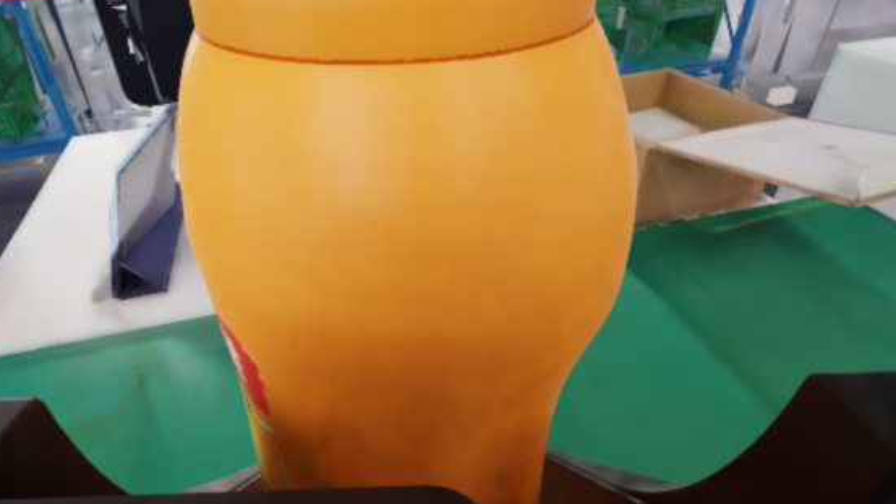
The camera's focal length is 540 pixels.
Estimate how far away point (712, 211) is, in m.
0.709
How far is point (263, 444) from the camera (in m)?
0.085
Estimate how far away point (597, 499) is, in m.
0.101
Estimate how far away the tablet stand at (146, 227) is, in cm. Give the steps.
Actual size ≈ 17.7 cm
Opposite edges: (142, 136), (149, 294)
Size in pixels = sqrt((149 - 142)^2 + (294 - 136)^2) = 158 px
Depth = focal length * actual size / size in pixels = 540 * 17.7 / 158 = 60.5 cm
